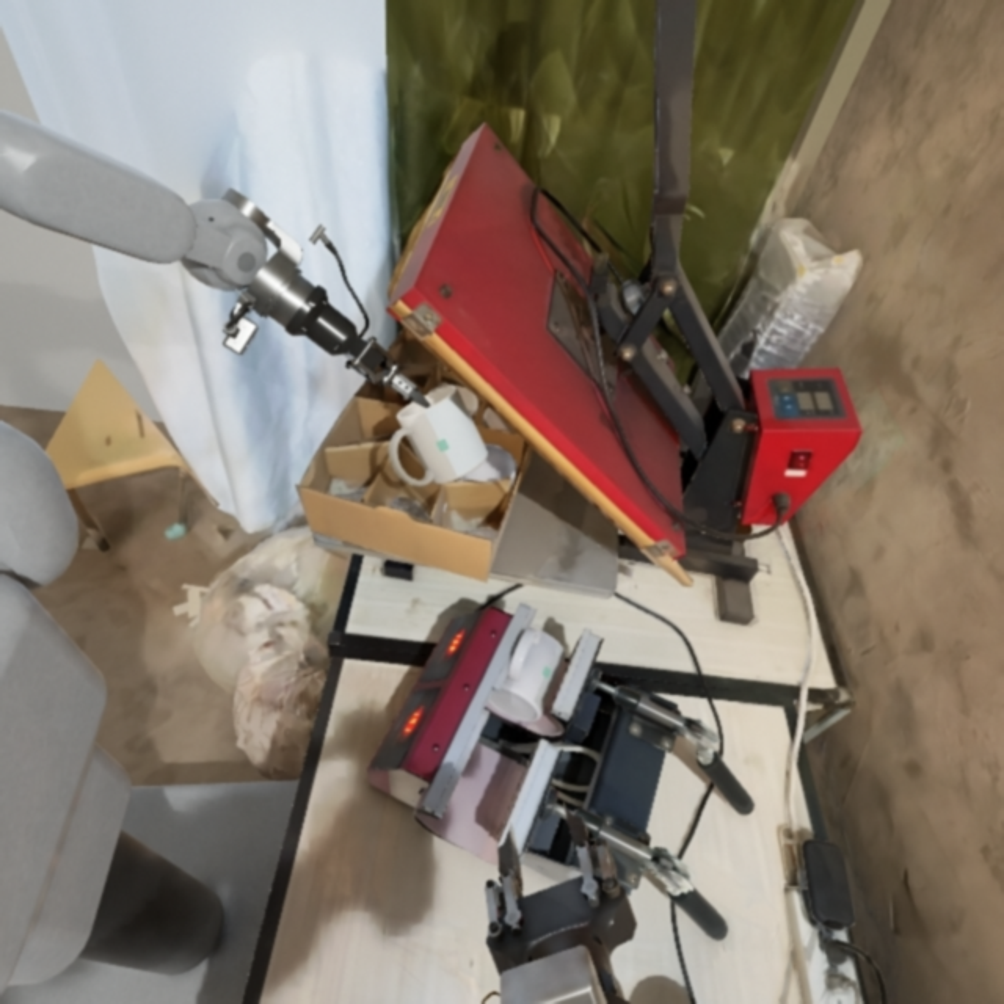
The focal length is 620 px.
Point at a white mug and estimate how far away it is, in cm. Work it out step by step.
Position in the image: (430, 432)
Endpoints: (390, 462), (473, 421)
Span in the image = √((473 - 390)² + (462 - 421)²) = 93 px
Actual span ≈ 11.7 cm
Distance from the camera = focal length × actual span / span in the image = 620 × 11.7 / 93 = 78.0 cm
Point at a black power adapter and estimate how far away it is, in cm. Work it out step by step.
Position in the image: (829, 902)
Endpoints: (807, 888), (848, 880)
Span in the image = √((848 - 807)² + (888 - 880)²) = 42 px
Actual span ≈ 5.1 cm
Distance from the camera = focal length × actual span / span in the image = 620 × 5.1 / 42 = 75.3 cm
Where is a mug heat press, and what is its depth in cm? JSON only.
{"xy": [447, 714], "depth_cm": 73.9}
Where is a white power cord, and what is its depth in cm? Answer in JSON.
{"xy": [794, 827], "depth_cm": 83.8}
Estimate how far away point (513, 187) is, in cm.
81.5
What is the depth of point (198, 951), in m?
1.00
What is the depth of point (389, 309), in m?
0.58
